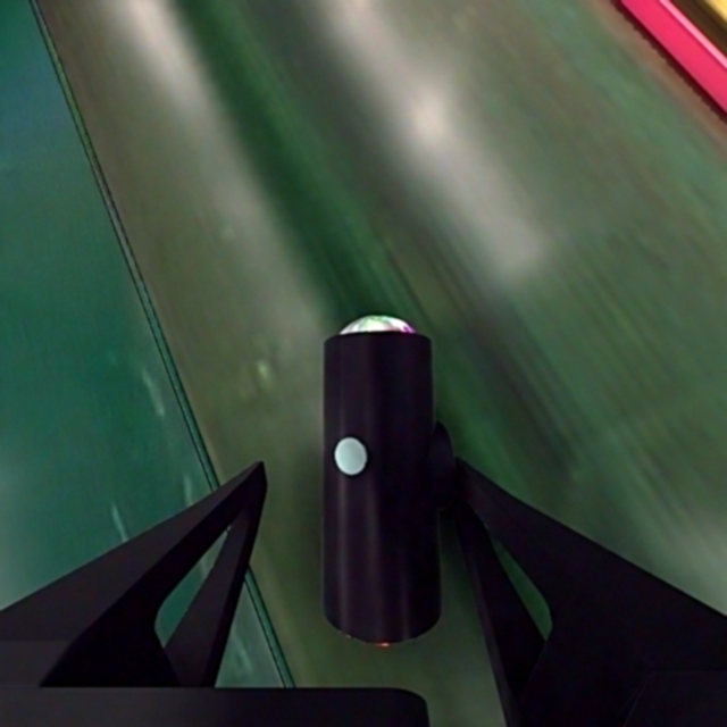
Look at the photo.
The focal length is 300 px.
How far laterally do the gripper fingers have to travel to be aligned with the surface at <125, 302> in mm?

133 to the left

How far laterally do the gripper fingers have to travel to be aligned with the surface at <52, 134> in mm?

202 to the left

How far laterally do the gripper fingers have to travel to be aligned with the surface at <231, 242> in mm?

71 to the left

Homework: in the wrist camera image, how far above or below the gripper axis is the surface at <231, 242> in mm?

83 up

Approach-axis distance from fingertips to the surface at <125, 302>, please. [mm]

78

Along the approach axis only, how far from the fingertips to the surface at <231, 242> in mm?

87

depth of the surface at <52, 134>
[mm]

198

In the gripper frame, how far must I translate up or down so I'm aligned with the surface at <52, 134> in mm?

147 up

